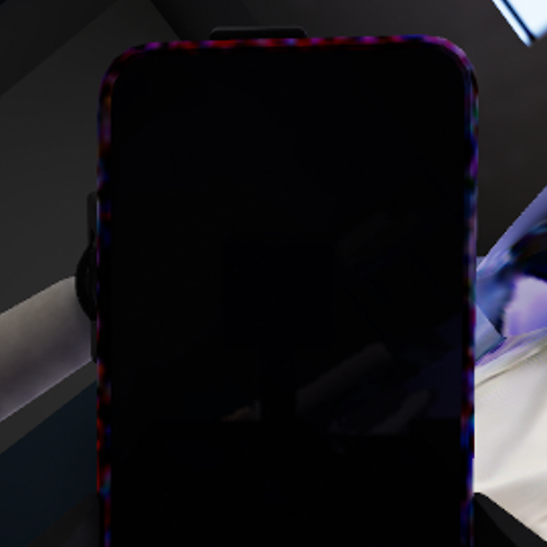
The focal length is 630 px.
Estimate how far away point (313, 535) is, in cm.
12.0
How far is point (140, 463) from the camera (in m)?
0.120
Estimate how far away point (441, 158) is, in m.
0.119
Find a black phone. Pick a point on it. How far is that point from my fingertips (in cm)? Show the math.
Where the fingertips would meet: at (285, 516), depth ~ 12.7 cm
Black phone: at (216, 368), depth ~ 11.9 cm
Ahead = object depth - fingertip depth = 11.9 - 12.7 = -0.8 cm
Right of the fingertips ~ -1.3 cm
Down from the fingertips ~ -3.1 cm
Straight-line distance = sqrt(ahead**2 + right**2 + down**2) = sqrt((-0.8)**2 + (-1.3)**2 + (-3.1)**2) = 3.5 cm
